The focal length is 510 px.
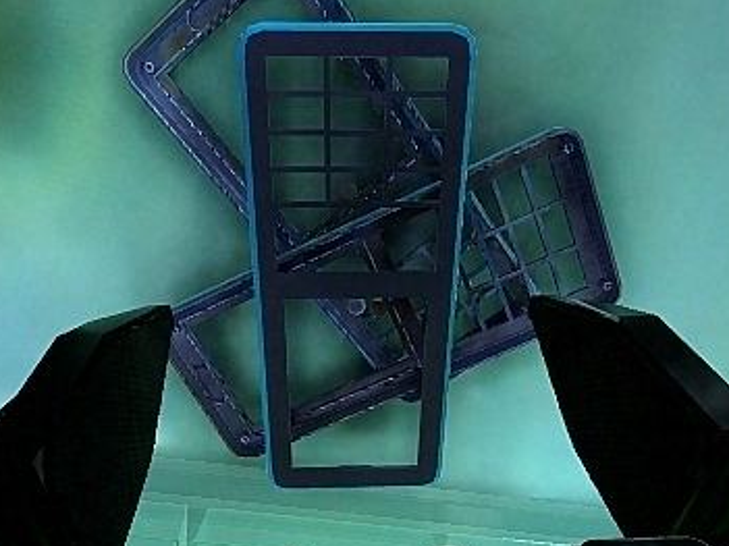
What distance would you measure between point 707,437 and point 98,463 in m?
0.079

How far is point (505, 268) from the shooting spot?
0.534 ft

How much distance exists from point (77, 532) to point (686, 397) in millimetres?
79

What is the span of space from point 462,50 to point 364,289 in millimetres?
61

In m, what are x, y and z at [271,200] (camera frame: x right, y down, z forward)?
(-0.024, -0.018, 0.130)

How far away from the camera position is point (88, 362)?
0.069 meters

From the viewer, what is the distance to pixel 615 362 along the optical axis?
8.0 centimetres

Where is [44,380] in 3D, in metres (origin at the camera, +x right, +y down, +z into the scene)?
(-0.043, 0.014, 0.065)

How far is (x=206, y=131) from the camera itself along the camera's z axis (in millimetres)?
146

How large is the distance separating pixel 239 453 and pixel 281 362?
1.64 inches

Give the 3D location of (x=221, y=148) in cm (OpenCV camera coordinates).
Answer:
(-4.1, -3.4, 14.7)

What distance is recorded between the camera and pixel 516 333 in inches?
6.28

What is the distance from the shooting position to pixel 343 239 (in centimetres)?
14.8

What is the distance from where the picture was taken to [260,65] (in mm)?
121

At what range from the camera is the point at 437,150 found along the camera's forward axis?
0.482ft

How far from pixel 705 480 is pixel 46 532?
0.270 feet

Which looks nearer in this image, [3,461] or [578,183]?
[3,461]

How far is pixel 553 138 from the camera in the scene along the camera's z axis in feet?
0.474

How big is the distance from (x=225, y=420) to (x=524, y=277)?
4.11 inches
